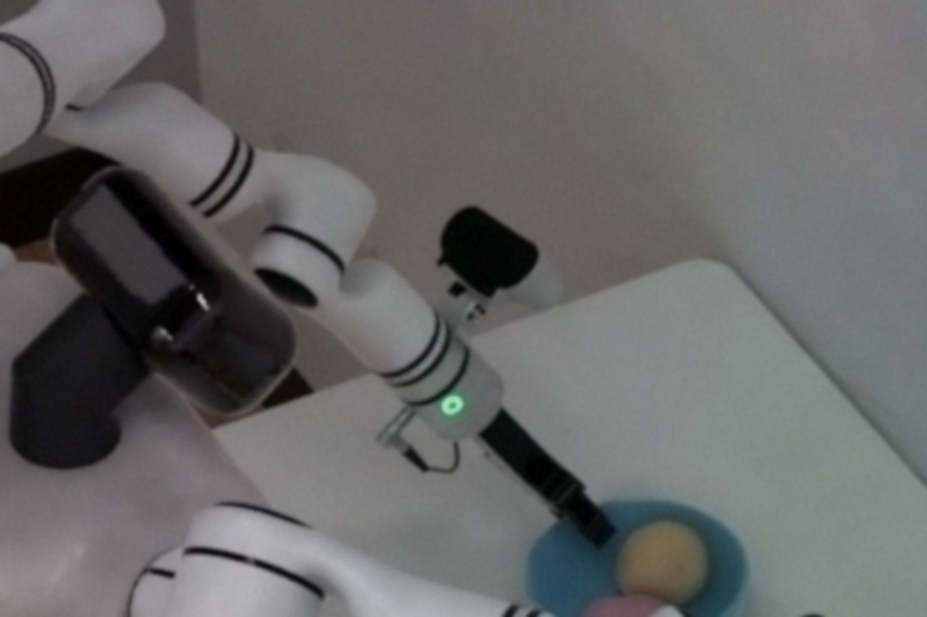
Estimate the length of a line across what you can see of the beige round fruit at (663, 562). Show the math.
True size ≈ 6.1 cm
Endpoints: (619, 552), (707, 572)
Apparent size = √((707 - 619)² + (572 - 552)²) = 90 px
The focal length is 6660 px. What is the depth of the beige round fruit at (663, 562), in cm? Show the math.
Distance = focal length · true size / apparent size = 6660 · 6.1 / 90 = 451.4 cm
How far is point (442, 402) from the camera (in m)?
4.342
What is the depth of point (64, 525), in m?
3.747
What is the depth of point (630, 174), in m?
4.910
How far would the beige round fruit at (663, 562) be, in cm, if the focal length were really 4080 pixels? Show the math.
Distance = focal length · true size / apparent size = 4080 · 6.1 / 90 = 276.5 cm
